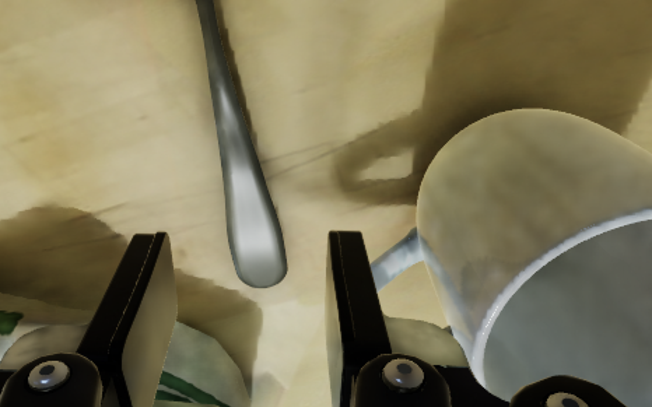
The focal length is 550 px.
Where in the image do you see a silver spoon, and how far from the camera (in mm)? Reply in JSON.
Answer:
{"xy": [259, 252], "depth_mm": 235}

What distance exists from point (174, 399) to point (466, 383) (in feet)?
0.702

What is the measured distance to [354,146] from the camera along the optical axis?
0.729 feet

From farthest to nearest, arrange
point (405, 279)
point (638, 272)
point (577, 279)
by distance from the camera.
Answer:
point (405, 279), point (577, 279), point (638, 272)

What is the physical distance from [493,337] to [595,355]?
0.109 ft

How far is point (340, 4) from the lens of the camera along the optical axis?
0.198 metres

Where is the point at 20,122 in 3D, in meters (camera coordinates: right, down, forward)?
(-0.119, -0.032, 0.206)

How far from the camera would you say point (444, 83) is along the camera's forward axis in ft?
0.702

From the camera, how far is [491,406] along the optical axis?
2.91 inches

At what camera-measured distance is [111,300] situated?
0.287ft

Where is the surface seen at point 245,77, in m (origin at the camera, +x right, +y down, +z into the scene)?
(-0.031, -0.047, 0.206)

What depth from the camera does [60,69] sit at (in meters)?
0.198

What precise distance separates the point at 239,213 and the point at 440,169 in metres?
0.083

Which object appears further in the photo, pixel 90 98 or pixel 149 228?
pixel 149 228

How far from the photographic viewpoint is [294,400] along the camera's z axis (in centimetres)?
28.3

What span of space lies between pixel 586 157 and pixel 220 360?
18.3 centimetres

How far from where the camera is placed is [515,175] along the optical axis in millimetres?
161

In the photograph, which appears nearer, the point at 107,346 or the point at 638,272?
the point at 107,346
